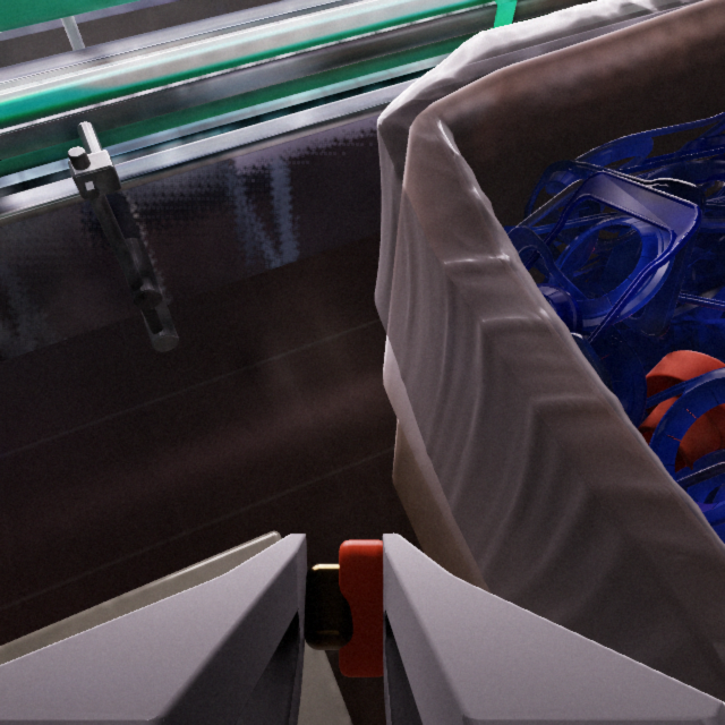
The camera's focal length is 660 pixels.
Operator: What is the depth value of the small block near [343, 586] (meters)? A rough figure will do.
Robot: 0.1
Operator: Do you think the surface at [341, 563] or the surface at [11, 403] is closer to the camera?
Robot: surface at [341, 563]
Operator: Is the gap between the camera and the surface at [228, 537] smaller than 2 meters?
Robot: yes
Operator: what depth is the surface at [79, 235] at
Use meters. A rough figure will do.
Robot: 0.6
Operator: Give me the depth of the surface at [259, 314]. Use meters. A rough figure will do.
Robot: 1.5
